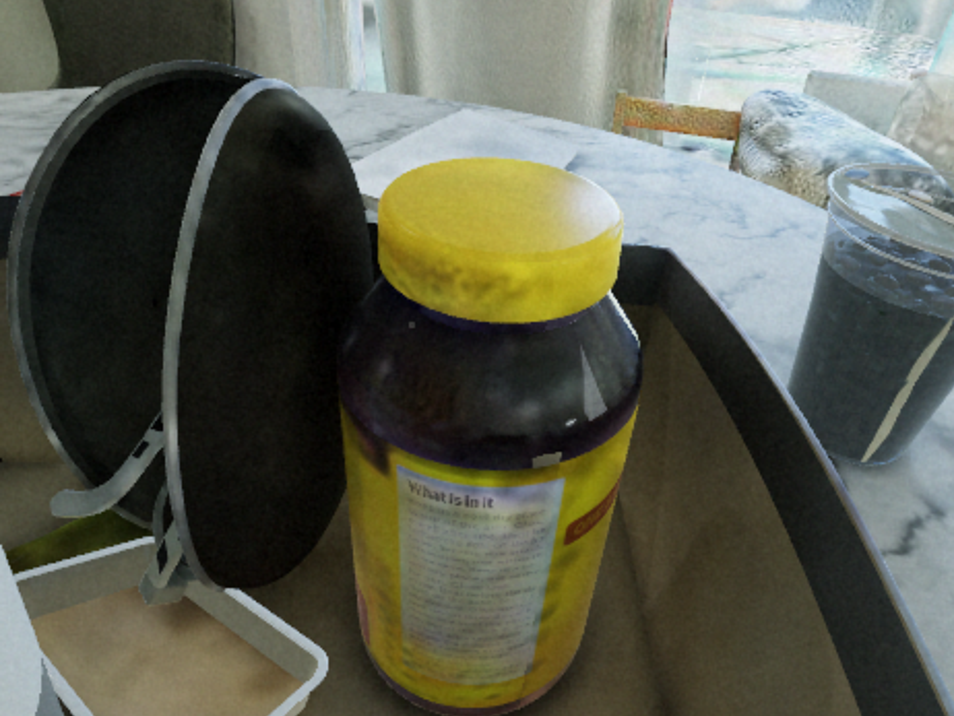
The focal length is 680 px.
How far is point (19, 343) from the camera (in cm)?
18.3
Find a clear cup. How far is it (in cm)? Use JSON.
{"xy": [884, 327], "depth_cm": 28.1}
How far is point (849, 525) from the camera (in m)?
0.146
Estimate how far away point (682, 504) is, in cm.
22.9
